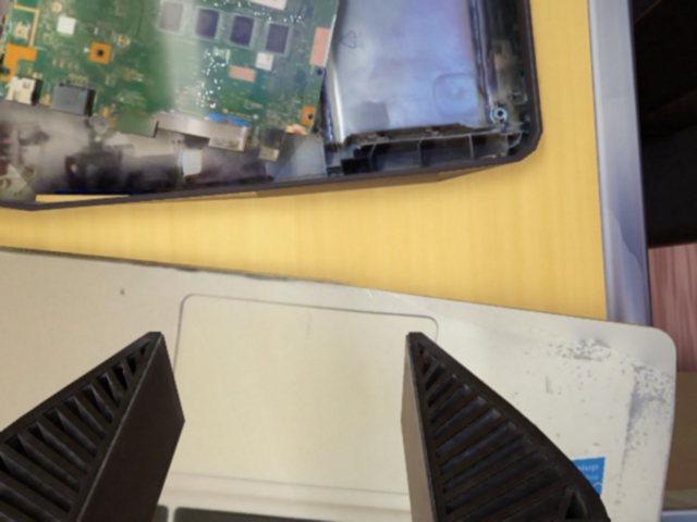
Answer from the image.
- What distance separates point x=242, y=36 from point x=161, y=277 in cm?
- About 10.8 centimeters.
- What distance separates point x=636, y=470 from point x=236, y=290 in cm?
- About 18.4 centimeters.
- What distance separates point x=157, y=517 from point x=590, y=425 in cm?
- About 18.5 centimeters.
